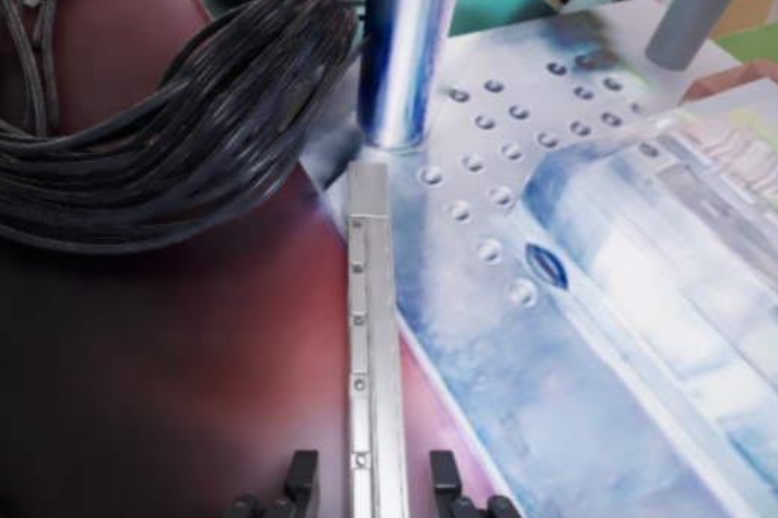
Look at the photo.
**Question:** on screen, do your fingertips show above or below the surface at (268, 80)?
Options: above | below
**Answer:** below

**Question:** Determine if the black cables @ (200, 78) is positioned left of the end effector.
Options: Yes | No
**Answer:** Yes

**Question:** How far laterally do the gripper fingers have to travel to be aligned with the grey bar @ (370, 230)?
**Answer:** Left 2 mm.

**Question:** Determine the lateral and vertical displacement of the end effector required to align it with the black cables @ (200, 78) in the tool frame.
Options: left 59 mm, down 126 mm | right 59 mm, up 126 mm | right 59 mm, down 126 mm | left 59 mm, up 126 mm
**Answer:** left 59 mm, up 126 mm

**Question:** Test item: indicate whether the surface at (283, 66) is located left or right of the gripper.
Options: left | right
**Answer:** left

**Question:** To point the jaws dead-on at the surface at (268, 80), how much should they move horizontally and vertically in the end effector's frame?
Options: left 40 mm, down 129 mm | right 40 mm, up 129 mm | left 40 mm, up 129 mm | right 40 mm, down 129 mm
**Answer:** left 40 mm, up 129 mm

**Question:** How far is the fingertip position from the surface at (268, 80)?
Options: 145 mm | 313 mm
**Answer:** 145 mm

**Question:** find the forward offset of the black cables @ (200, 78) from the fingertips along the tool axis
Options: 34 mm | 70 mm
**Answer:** 34 mm

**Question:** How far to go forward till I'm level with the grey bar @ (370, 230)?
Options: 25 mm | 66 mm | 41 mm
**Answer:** 66 mm

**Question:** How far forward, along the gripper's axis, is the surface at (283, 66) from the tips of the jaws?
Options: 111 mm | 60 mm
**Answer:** 60 mm

